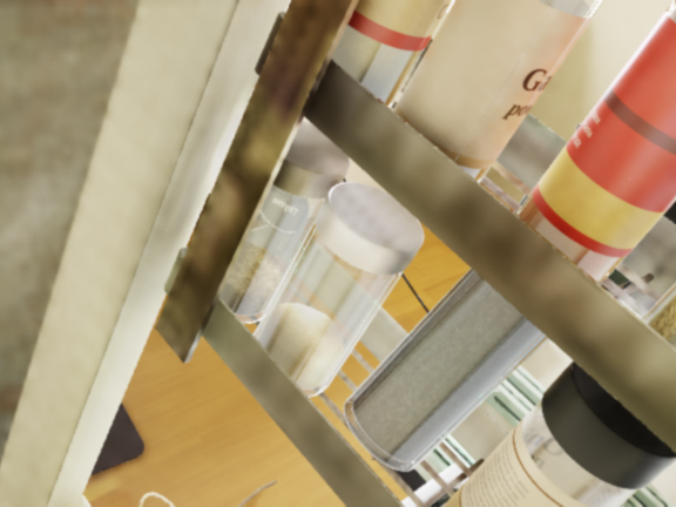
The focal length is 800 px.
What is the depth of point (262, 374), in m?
0.356
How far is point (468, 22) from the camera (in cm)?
26.0
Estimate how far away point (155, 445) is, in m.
2.063
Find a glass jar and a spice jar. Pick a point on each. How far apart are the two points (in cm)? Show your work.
Glass jar: pixel (414, 403), depth ≈ 32.4 cm
Spice jar: pixel (351, 252), depth ≈ 31.0 cm
Gap across the image ≈ 6.6 cm
Depth gap = 32.4 - 31.0 = 1.4 cm
Distance = sqrt(gap across the image^2 + depth gap^2) = sqrt(6.6^2 + 1.4^2) = 6.7 cm
